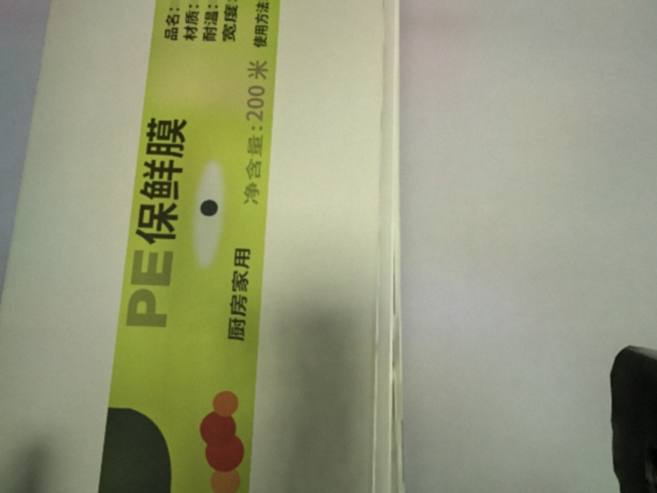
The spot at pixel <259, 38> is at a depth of 17.9 centimetres.
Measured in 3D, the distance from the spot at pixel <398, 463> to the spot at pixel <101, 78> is 9.8 centimetres.
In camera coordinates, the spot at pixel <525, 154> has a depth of 26.1 centimetres.
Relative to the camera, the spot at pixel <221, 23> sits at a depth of 18.0 centimetres.
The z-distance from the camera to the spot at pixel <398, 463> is 16.7 centimetres.
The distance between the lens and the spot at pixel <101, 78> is 17.6 centimetres.
